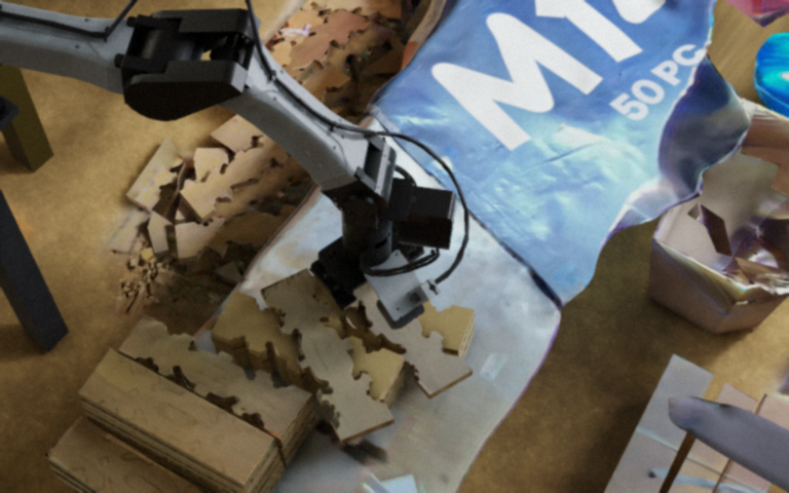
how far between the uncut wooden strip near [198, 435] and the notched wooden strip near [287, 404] 11 cm
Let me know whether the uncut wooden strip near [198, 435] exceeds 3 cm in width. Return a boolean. true
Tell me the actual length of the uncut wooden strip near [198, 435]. 24 cm
